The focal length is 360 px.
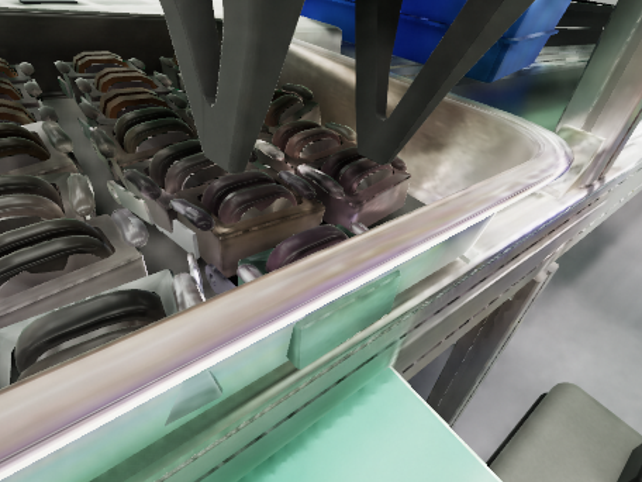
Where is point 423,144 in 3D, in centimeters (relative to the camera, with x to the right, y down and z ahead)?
(6.0, -5.6, 20.5)

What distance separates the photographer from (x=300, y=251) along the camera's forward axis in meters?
0.11

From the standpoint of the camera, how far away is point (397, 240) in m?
0.09

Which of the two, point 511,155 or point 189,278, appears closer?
point 189,278

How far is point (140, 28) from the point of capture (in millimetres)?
297

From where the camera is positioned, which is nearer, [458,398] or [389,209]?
[389,209]

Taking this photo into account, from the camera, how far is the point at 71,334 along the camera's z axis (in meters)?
0.09

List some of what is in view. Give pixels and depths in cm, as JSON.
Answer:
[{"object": "boxy component", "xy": [342, 322], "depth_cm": 11.3}]

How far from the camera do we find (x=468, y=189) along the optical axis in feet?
0.36

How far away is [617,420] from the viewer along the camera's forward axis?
0.69 m

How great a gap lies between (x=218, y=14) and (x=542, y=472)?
0.85m

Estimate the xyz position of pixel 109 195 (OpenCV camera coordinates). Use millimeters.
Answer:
(-104, -23, 192)

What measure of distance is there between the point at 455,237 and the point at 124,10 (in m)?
0.40

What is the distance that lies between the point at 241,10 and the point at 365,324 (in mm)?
97

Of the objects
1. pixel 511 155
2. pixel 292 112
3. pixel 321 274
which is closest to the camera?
pixel 321 274

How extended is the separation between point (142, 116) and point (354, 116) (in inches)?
4.89

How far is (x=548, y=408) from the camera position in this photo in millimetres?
710

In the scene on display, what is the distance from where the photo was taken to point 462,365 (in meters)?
0.40
